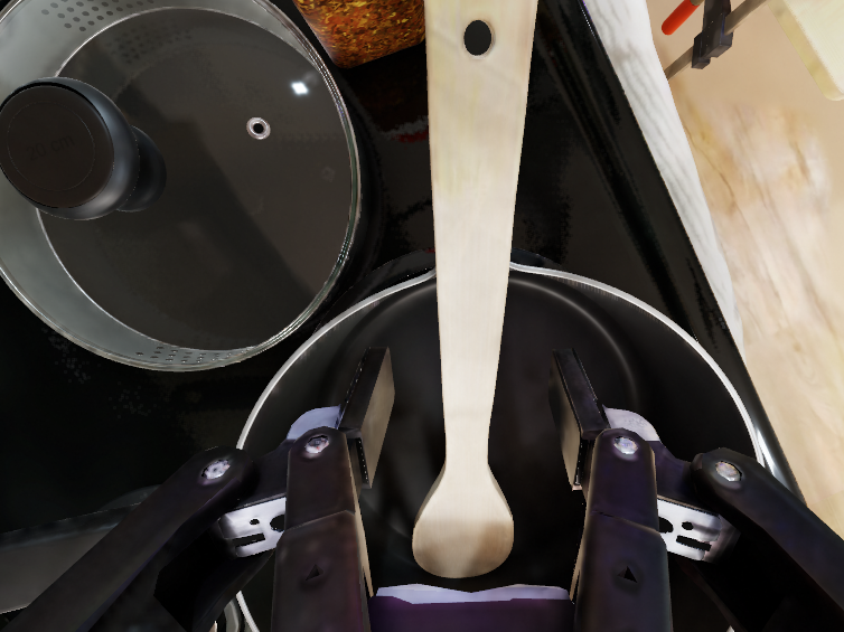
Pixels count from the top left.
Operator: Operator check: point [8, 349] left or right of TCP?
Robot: left
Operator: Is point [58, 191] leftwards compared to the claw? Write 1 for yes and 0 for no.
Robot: 1
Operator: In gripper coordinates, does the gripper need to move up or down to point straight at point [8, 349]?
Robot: down
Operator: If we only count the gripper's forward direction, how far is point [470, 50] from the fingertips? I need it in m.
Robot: 0.156
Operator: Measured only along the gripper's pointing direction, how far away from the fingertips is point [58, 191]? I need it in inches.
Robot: 1.7
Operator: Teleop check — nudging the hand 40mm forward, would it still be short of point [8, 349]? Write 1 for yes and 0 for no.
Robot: 1
